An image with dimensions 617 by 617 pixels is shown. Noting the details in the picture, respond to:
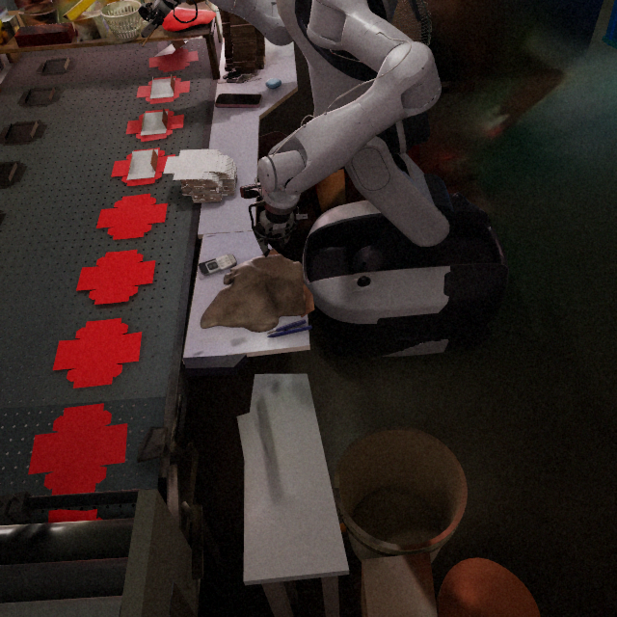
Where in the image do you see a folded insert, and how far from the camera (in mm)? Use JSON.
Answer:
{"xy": [139, 168], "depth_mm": 1844}

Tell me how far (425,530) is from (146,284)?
110.5 cm

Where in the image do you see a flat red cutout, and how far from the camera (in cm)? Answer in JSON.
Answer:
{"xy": [108, 282], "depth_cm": 151.2}

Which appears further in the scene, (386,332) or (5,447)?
(386,332)

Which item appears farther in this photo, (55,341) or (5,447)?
(55,341)

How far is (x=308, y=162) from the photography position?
3.859 feet

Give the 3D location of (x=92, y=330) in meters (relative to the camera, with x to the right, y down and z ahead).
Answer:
(-0.512, 0.051, 1.405)

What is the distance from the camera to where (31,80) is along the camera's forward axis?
2.297 metres

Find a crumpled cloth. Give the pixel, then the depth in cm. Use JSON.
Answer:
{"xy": [254, 281], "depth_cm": 147.7}

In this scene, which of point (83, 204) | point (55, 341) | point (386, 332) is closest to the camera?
point (55, 341)

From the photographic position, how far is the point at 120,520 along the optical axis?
105.7 cm

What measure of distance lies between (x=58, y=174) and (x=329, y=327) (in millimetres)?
1015

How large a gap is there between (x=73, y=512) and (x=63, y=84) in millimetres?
1761

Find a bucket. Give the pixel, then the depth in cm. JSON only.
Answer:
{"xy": [421, 488], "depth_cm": 183.9}

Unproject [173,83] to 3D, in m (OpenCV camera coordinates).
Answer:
(-0.496, -0.825, 2.174)

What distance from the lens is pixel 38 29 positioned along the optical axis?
2.078 m

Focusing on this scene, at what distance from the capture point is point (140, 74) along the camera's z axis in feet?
7.469

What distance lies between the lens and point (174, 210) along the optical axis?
5.569 feet

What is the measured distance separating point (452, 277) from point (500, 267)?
0.181 m

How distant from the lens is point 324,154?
1167 mm

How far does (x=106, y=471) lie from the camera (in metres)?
1.177
